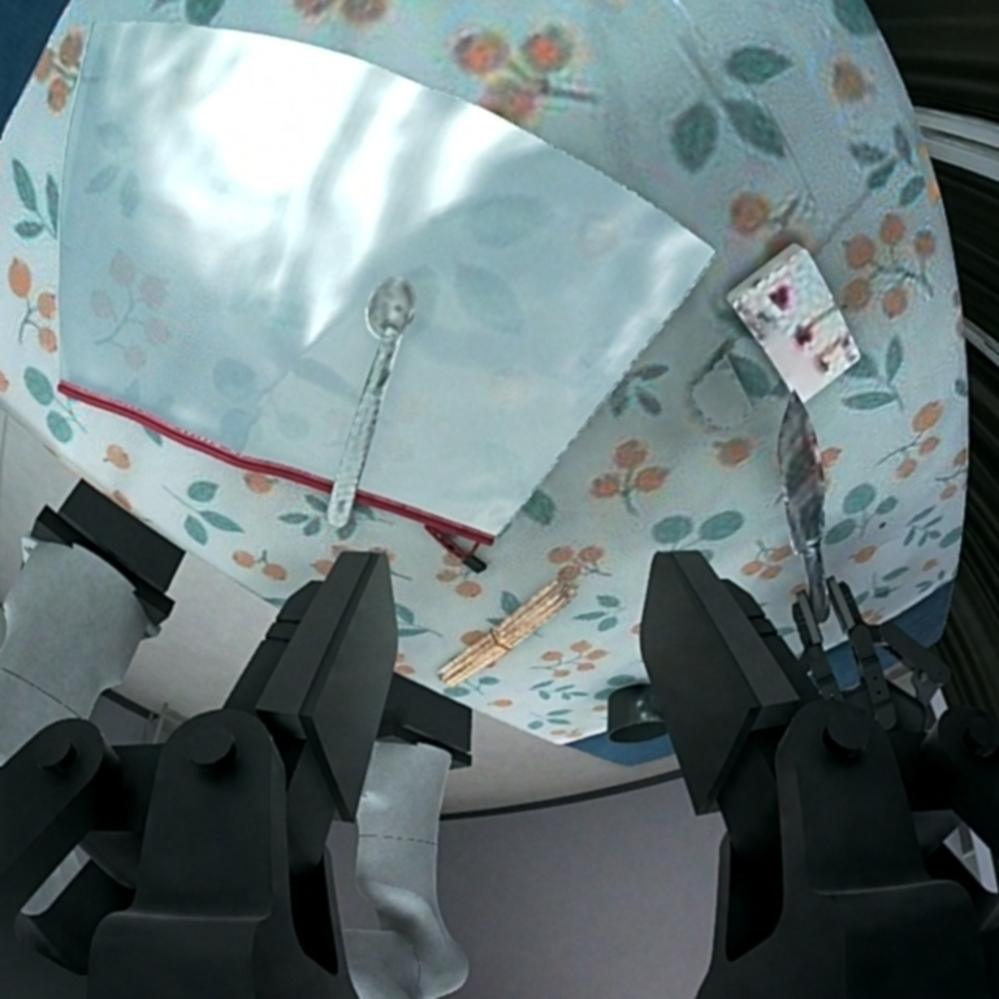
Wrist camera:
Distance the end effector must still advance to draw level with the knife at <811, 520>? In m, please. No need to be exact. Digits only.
0.14

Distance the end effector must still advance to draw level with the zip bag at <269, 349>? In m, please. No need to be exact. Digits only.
0.19

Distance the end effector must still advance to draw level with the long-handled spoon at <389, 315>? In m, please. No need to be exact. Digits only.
0.18

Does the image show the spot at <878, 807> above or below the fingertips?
below

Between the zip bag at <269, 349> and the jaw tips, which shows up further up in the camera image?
the zip bag at <269, 349>

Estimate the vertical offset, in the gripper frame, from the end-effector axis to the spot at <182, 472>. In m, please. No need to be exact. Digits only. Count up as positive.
-0.06

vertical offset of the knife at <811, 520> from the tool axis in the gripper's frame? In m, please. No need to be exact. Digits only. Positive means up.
-0.05

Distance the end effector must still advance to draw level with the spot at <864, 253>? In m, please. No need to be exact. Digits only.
0.17

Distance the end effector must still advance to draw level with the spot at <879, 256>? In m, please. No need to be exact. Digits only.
0.17

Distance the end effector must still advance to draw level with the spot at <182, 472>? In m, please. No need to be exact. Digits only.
0.22

